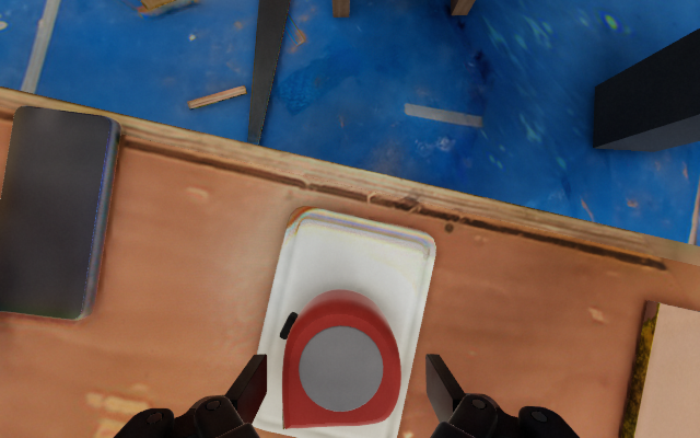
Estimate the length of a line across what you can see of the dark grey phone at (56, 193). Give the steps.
Physical size ≈ 15.5 cm
Edges: (38, 316), (69, 111)
Apparent size = √((69 − 38)² + (316 − 111)²) = 207 px
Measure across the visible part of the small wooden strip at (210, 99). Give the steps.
Physical size ≈ 12.2 cm
Edges: (188, 106), (245, 89)
Apparent size = √((245 − 188)² + (106 − 89)²) = 59 px
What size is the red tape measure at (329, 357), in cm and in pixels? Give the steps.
Physical size ≈ 6.9 cm
Edges: (283, 359), (399, 356)
Apparent size = √((399 − 283)² + (359 − 356)²) = 116 px
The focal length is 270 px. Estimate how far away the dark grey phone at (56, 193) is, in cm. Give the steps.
Depth = focal length × physical size / apparent size = 270 × 15.5 / 207 = 20.2 cm
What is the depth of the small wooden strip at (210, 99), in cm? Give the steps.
Depth = focal length × physical size / apparent size = 270 × 12.2 / 59 = 55.8 cm
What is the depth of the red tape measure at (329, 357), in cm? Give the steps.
Depth = focal length × physical size / apparent size = 270 × 6.9 / 116 = 16.1 cm
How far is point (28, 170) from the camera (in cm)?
20.0
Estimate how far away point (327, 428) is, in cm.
20.2
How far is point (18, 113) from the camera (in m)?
0.20
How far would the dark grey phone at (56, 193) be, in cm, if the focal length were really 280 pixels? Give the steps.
Depth = focal length × physical size / apparent size = 280 × 15.5 / 207 = 21.0 cm
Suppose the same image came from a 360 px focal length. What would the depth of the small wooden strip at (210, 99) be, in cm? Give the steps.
Depth = focal length × physical size / apparent size = 360 × 12.2 / 59 = 74.4 cm
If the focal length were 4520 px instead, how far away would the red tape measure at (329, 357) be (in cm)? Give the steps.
Depth = focal length × physical size / apparent size = 4520 × 6.9 / 116 = 268.9 cm
